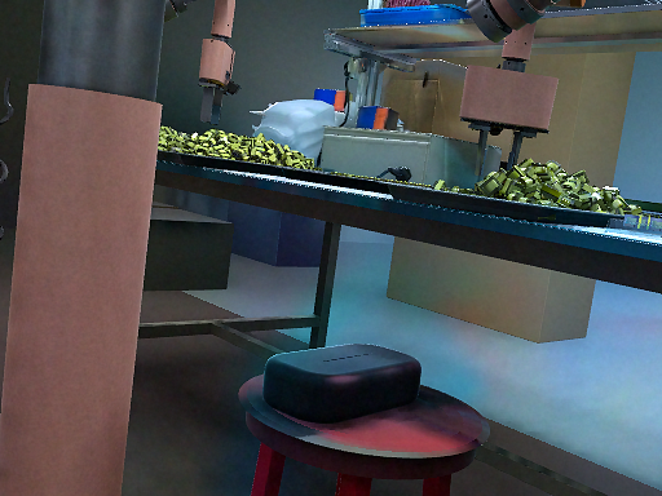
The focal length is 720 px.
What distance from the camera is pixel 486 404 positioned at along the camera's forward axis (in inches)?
100.37

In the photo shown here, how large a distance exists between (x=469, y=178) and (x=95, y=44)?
1029mm

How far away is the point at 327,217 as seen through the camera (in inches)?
50.46

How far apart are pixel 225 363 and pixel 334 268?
1.805 ft

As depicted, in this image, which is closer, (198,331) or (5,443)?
(5,443)

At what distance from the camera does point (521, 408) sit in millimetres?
2559

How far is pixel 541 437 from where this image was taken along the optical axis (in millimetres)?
2284

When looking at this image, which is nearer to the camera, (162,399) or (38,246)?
(38,246)

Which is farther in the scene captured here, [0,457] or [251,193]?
[251,193]

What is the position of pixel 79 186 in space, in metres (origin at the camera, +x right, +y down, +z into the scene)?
(-0.324, -0.079, 0.927)

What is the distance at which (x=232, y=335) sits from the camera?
2359 mm

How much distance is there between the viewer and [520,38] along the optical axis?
3.675ft

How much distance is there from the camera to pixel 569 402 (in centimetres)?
272.2

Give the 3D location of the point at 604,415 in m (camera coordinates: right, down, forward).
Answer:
(0.995, 0.609, 2.615)

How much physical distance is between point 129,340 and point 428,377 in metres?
1.941

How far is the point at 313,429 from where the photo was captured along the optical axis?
2.763 ft

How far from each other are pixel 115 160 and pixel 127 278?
16.3 cm
